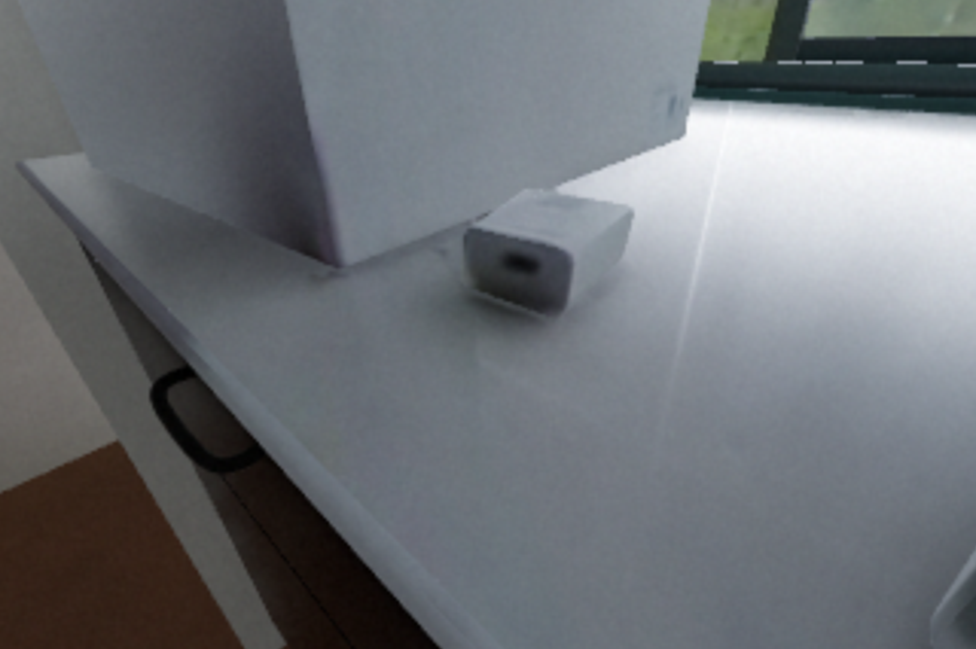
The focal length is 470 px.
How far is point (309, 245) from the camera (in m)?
0.180
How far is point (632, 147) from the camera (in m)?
0.331
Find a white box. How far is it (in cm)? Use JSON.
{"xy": [211, 71], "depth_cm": 17.2}
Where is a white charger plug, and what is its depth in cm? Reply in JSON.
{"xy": [532, 266], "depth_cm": 13.6}
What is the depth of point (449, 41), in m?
0.180
